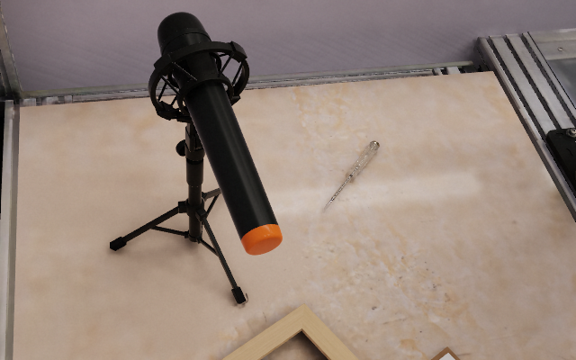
How far away does the black microphone near (x=209, y=104) sit from the point where this was shot? I need it in cm. Digits only.
63.0
At what distance from the camera does the spot at pixel (x=382, y=42) appear? I need it in cm. Digits only.
115.1
What's the range from the camera to the spot at pixel (x=66, y=132)? I need it in cm. Digits only.
96.5
Tell me which of the clear handled screwdriver near (x=366, y=158) and the spot at pixel (x=504, y=65) is more distant from the lens.
spot at pixel (x=504, y=65)
